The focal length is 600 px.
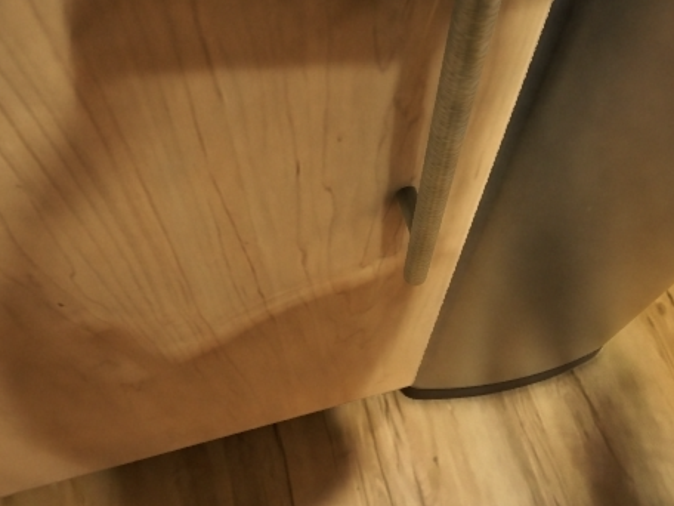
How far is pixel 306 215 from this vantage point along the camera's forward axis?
273 millimetres

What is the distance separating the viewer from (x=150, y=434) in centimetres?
52.0

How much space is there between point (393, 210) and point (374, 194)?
2.1 centimetres

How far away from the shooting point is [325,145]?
9.11 inches

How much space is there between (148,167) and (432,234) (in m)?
0.114

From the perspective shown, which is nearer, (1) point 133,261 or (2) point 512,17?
(2) point 512,17

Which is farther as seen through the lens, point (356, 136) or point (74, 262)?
point (74, 262)

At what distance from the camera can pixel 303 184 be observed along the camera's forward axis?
0.251m

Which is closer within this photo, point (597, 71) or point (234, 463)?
point (597, 71)

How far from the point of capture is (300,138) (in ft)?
0.734

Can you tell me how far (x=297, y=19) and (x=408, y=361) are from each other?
1.318 ft

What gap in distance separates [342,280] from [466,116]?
0.574ft

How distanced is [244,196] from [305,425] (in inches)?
19.49

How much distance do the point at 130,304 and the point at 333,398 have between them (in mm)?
312

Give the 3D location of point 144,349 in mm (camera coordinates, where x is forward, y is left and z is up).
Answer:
(360, 113, -57)

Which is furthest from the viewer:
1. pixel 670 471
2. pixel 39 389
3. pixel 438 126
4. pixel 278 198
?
pixel 670 471

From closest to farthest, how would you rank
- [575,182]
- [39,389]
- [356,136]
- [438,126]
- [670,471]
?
[438,126] < [356,136] < [575,182] < [39,389] < [670,471]

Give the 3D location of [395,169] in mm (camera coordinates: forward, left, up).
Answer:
(258, -25, 36)

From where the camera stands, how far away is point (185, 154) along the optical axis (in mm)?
216

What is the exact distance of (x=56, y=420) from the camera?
43.0cm

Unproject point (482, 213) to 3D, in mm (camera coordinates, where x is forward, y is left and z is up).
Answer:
(342, -84, 23)

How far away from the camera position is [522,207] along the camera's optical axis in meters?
0.334

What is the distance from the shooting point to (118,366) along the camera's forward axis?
37.2 cm
